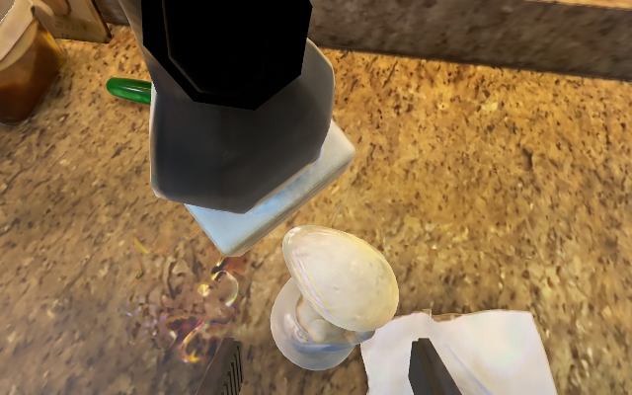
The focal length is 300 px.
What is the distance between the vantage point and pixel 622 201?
0.275 meters

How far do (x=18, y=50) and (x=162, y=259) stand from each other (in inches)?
9.31

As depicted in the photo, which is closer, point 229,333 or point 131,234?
point 229,333

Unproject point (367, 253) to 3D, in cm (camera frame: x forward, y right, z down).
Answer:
(11.3, 2.0, 2.1)

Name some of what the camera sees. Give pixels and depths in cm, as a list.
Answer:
- clear lidded tub (46, 57): 30.1 cm
- green screwdriver (135, 87): 29.0 cm

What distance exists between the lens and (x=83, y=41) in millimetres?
341

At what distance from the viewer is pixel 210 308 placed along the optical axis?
0.788ft

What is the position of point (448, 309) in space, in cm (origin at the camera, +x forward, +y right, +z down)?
(24.1, 10.8, 9.1)

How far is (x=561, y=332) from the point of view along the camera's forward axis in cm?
23.5

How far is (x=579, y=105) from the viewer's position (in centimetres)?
31.3

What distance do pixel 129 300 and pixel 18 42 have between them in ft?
0.843

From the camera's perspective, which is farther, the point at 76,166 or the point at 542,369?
the point at 76,166

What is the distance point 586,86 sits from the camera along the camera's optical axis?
32.2 centimetres

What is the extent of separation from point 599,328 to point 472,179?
0.151 meters

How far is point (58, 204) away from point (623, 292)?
49.7 centimetres

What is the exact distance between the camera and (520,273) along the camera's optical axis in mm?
251

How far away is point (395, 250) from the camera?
258 millimetres

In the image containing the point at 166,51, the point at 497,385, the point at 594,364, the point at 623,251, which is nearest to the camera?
the point at 166,51
